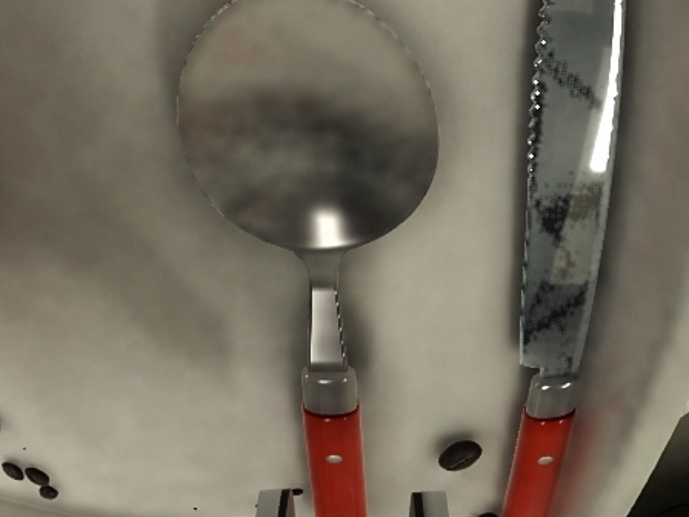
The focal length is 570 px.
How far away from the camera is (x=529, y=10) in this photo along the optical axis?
8.2 centimetres

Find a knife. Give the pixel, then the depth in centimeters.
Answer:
(579, 96), 8.7 centimeters

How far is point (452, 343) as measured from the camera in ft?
0.438

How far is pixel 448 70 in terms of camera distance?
90 mm

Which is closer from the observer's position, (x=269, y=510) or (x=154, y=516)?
(x=269, y=510)

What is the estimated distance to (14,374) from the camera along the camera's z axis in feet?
0.522

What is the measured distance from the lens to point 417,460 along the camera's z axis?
6.71 inches

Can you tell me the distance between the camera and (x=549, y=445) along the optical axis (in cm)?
14.5

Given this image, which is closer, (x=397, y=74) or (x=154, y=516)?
(x=397, y=74)

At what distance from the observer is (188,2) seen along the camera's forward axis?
0.084 m

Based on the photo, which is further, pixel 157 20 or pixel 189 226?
pixel 189 226

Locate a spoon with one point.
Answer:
(266, 100)

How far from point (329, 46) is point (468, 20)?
2.8 centimetres

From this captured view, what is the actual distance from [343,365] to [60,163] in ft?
0.248

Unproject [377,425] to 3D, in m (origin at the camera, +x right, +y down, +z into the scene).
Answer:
(0.009, 0.047, 0.158)

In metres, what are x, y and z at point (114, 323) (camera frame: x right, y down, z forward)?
(-0.058, 0.018, 0.137)

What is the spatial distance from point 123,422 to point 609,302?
144mm

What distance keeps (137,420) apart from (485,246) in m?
0.119

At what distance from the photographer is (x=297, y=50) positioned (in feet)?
0.234
